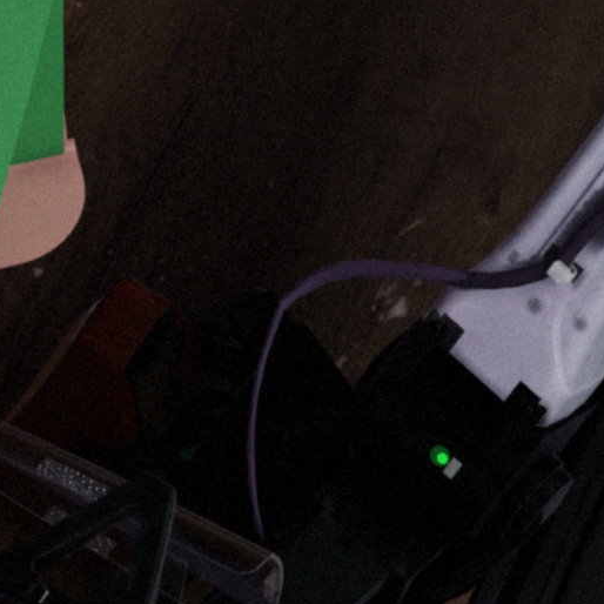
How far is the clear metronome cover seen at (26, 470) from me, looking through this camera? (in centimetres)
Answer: 138 centimeters
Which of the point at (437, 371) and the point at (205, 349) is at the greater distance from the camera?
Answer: the point at (205, 349)
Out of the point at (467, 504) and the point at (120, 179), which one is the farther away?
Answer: the point at (120, 179)
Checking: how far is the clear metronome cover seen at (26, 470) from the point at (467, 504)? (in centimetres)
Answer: 17 centimeters
